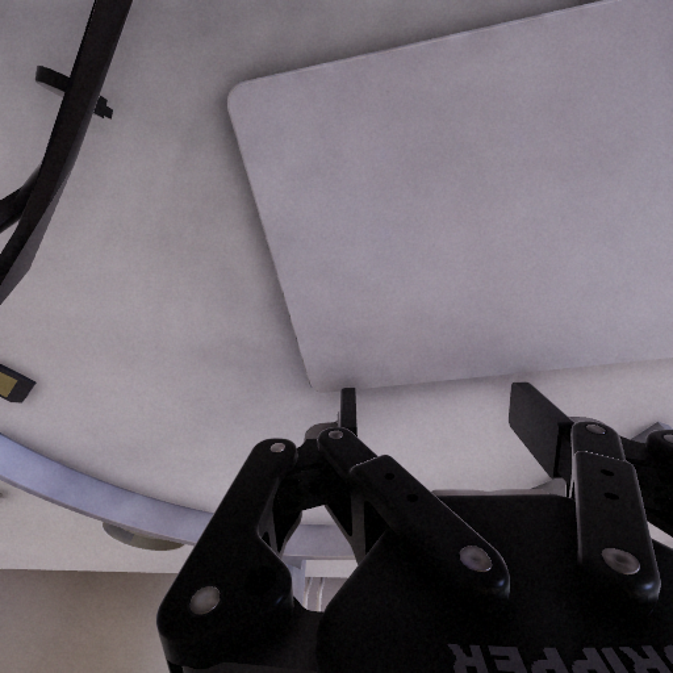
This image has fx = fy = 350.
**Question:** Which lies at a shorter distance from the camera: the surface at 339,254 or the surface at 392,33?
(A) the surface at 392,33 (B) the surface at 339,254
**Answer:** A

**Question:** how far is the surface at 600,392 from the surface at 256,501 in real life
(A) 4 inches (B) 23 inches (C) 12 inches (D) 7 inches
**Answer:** D

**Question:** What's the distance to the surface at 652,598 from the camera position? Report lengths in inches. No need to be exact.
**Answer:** 2 inches.

